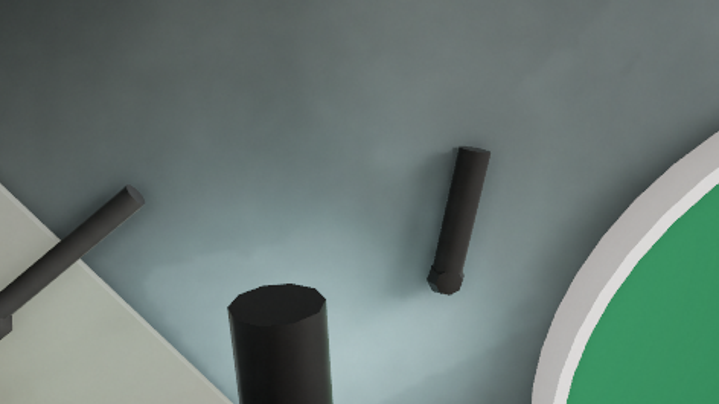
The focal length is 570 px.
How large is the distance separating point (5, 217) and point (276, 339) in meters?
0.247

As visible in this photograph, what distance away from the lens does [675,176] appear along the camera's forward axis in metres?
0.305

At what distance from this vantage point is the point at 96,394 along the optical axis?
0.991 ft

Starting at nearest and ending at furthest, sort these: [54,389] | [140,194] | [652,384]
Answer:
[140,194], [54,389], [652,384]

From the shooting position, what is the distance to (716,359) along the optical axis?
0.326m

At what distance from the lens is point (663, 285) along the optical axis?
1.007ft

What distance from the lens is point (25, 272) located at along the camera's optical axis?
0.268m

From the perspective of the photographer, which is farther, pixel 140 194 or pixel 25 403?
pixel 25 403

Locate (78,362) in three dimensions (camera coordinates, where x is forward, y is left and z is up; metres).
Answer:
(0.295, 0.155, -0.088)

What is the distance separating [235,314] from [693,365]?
319mm

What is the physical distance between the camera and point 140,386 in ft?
0.999

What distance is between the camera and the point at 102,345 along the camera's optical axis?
29.4 cm

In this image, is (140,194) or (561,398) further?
(561,398)

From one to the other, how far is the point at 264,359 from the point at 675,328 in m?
0.297

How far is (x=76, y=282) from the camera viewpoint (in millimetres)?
282

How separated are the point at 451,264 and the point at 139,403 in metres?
0.191

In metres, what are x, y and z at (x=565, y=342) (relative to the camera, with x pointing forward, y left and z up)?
(0.315, -0.109, -0.076)

